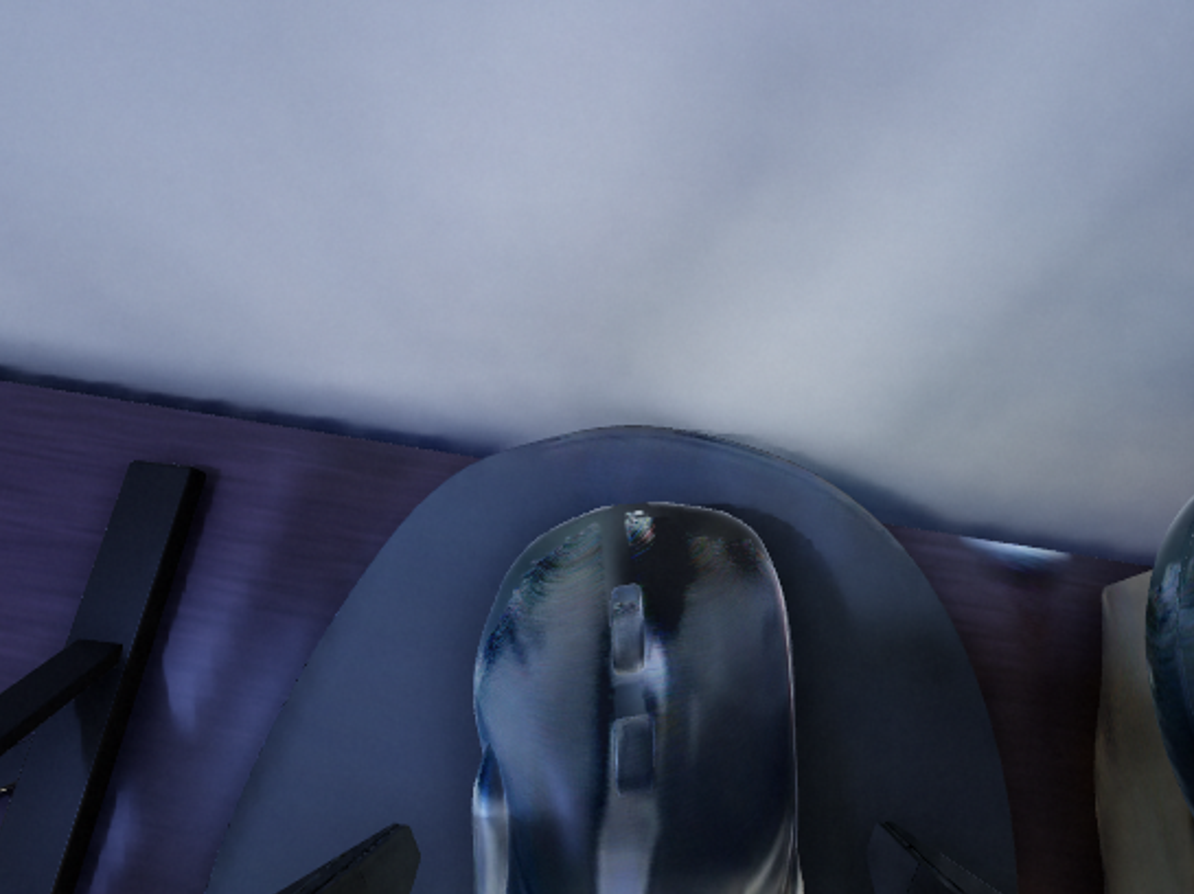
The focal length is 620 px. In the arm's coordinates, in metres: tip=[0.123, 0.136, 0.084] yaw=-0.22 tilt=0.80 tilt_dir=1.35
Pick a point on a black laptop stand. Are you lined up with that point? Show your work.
Black laptop stand: at (84, 693)
Where the gripper would land if lowered vertically: (645, 783)
Gap right in the image ≈ -0.132 m
Gap up in the image ≈ 0.020 m
Image right, in the arm's axes = (cos(yaw), sin(yaw)) = (cos(-0.22), sin(-0.22)) = (0.976, -0.218)
Image up, in the arm's axes = (-sin(yaw), cos(yaw)) = (0.218, 0.976)
Move = gap right · image right + gap up · image up = -0.132 · (0.976, -0.218) + 0.020 · (0.218, 0.976) = (-0.124, 0.048) m
Goal = tip + move = (0.123, 0.136) + (-0.124, 0.048) = (-0.001, 0.184) m
Distance to move = √((-0.124)² + 0.048²) = 0.133 m
Lined up (within 0.02 m)? 0.133 ≥ 0.02, so no
